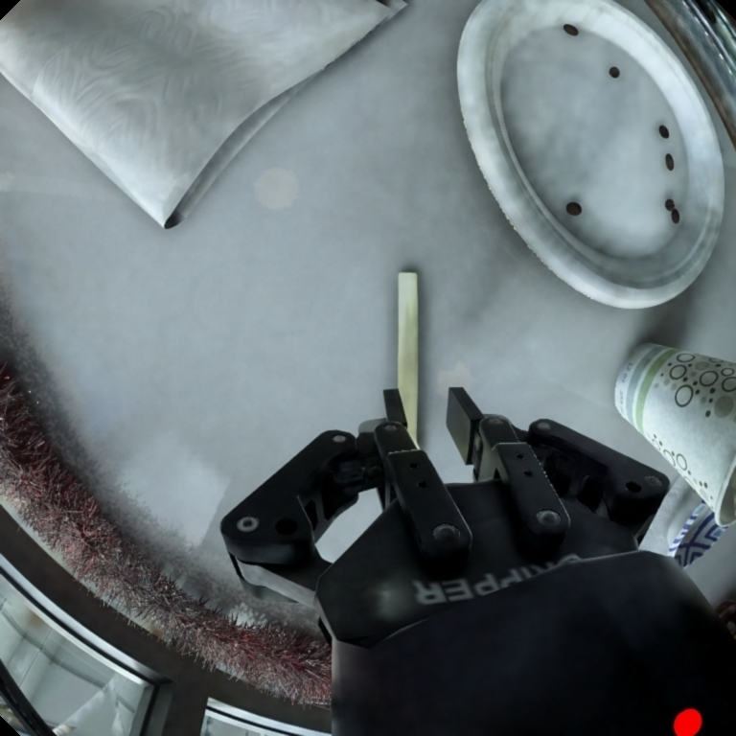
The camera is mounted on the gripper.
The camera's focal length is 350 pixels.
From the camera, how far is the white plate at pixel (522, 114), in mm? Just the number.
144
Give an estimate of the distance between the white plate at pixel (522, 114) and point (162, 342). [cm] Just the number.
24.1
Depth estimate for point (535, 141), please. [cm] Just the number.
14.9
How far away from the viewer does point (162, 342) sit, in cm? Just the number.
17.6
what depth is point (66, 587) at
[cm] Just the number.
21.7
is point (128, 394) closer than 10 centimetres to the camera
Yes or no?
No.
